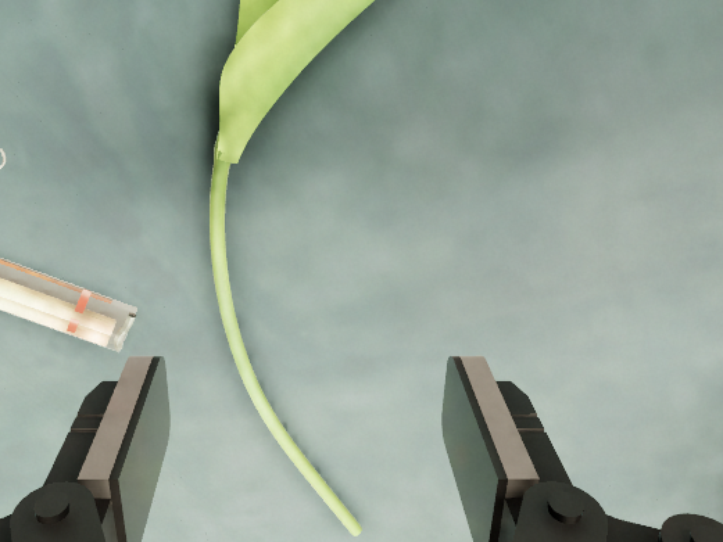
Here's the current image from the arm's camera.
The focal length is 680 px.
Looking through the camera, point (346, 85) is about 20.2 centimetres away.
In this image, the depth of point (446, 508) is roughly 29.3 centimetres.
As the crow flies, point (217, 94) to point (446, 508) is 19.2 centimetres.
